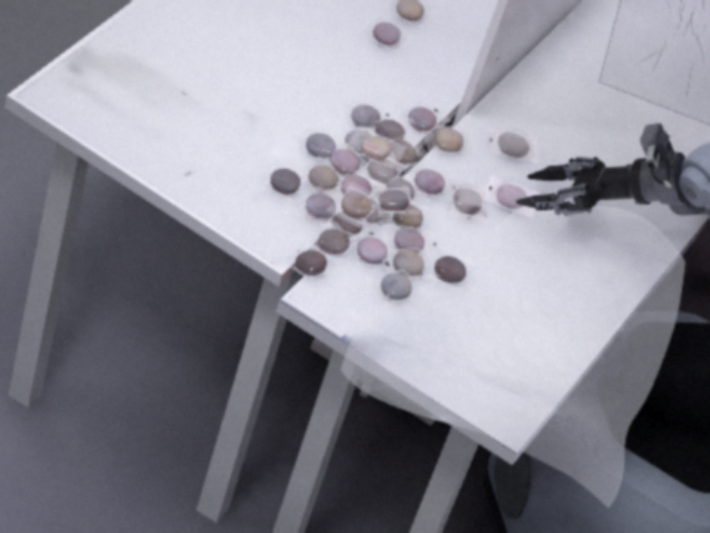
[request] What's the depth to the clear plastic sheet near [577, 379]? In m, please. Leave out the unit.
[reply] 3.32
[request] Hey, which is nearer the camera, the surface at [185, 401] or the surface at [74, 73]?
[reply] surface at [74, 73]
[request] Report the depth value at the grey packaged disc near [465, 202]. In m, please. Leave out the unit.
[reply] 3.50
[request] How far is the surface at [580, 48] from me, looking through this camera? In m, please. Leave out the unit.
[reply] 3.85
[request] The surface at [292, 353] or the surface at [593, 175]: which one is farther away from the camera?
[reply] surface at [292, 353]
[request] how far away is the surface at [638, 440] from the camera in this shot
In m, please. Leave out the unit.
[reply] 3.82
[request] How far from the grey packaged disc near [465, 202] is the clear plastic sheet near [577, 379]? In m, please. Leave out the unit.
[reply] 0.35
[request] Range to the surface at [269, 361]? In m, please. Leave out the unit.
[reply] 3.63
